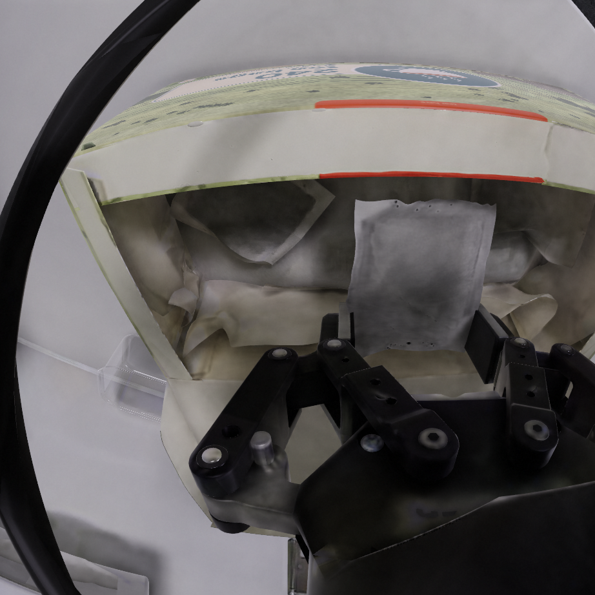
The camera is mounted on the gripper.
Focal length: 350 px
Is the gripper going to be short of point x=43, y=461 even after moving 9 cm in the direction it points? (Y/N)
N
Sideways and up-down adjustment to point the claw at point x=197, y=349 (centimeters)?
11.4 cm to the left, 2.8 cm down
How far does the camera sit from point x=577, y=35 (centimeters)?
Roughly 13.3 cm
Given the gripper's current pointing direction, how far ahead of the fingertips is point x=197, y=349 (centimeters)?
Roughly 1.2 cm
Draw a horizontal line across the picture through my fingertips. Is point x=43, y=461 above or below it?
Below
